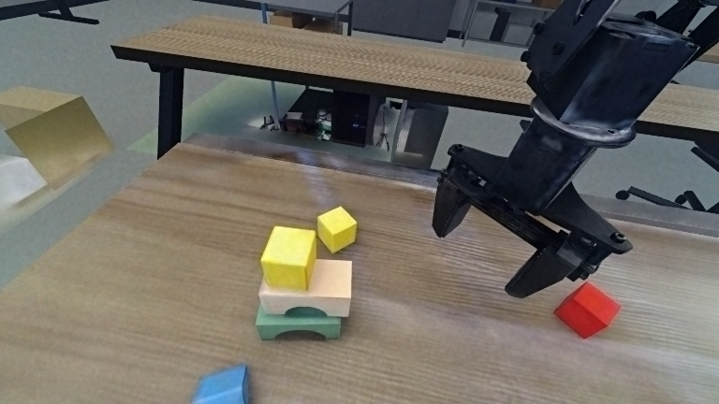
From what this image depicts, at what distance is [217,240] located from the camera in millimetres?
282

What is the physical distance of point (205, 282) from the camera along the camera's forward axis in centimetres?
24.9

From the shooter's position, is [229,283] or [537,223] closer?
[537,223]

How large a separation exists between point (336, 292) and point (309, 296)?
1.8cm

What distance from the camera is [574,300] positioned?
23.6cm

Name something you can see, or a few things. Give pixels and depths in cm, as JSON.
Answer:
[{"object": "beige arch block", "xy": [336, 272], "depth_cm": 20.0}, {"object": "yellow cube", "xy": [330, 226], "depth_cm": 26.8}, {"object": "red cube", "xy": [589, 309], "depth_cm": 23.1}]

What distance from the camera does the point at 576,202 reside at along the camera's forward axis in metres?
0.151

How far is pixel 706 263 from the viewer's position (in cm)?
32.2

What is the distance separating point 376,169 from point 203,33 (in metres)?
0.272

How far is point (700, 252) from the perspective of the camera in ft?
1.096

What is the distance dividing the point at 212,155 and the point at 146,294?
8.07 inches

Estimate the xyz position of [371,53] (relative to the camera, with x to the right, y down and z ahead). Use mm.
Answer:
(14, -182, 338)

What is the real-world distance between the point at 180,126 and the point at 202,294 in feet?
0.890

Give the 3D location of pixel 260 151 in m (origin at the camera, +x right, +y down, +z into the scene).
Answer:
(-0.142, -0.073, 0.396)

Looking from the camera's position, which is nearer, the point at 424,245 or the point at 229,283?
the point at 229,283

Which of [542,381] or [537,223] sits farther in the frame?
[542,381]

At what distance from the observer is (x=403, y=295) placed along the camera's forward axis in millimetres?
257

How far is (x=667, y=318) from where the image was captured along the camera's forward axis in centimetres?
26.5
